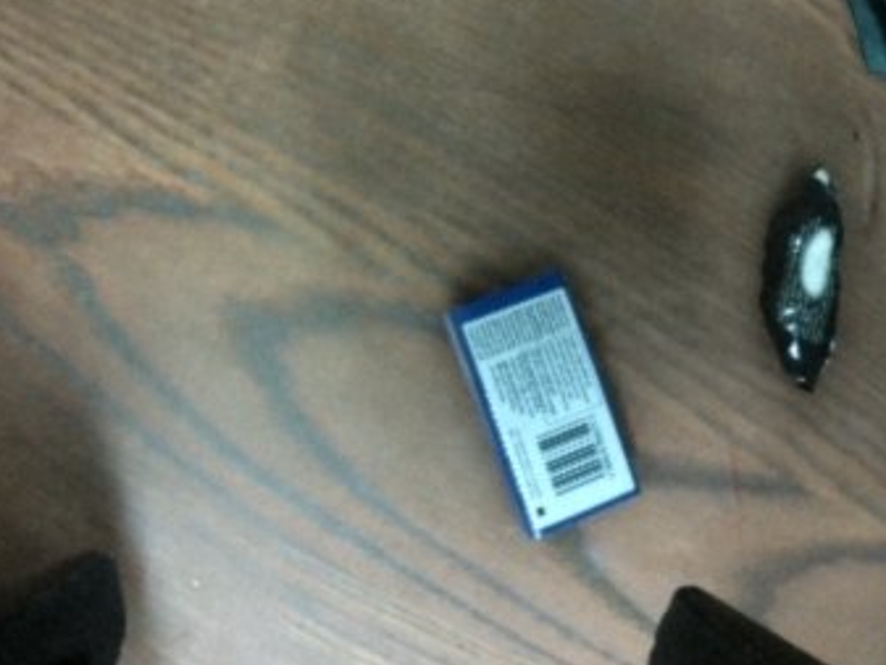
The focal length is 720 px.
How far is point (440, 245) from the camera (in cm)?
24.3
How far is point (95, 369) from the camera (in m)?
0.241
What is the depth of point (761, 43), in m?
0.249
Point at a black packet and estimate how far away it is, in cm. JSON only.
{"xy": [797, 311], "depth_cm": 22.3}
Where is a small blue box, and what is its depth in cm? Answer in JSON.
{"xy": [529, 382], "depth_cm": 21.4}
